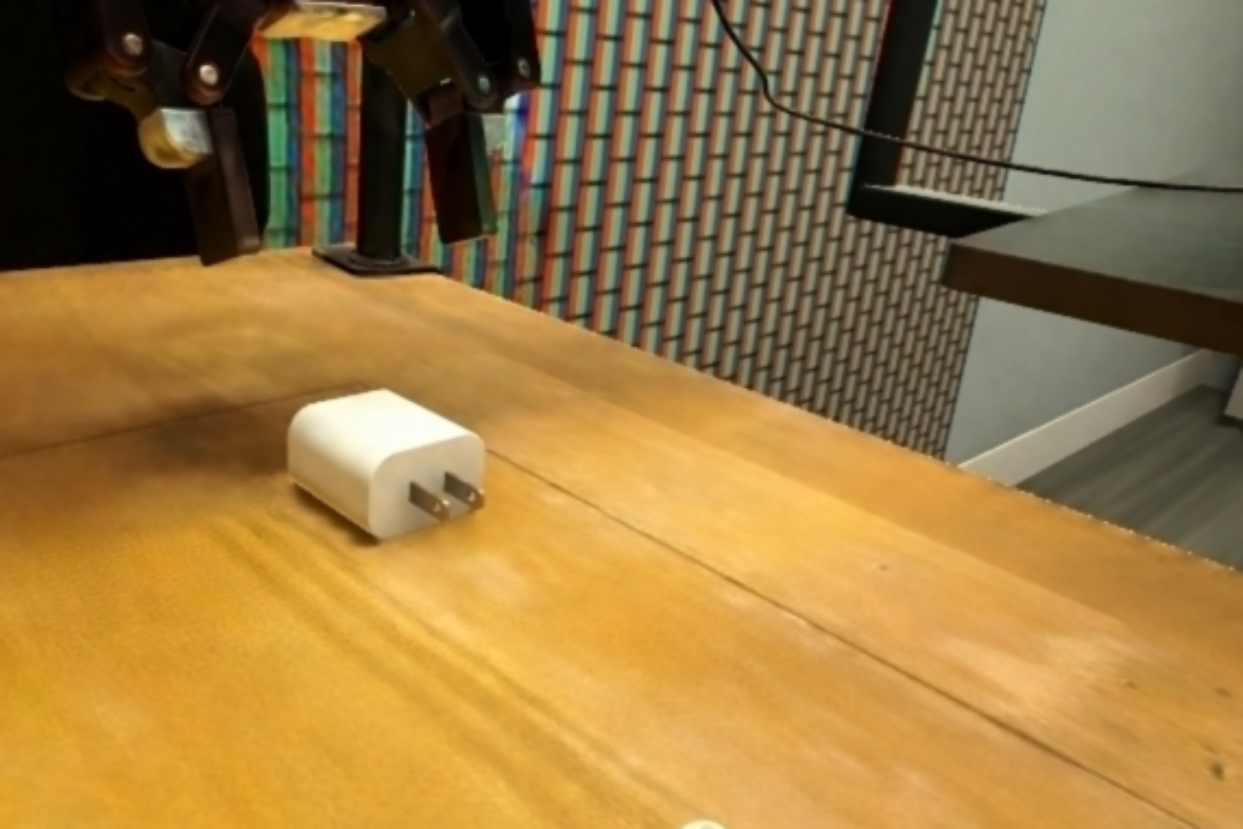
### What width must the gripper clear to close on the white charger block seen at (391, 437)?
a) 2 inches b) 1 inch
a

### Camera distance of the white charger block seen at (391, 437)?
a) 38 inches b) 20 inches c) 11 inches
c

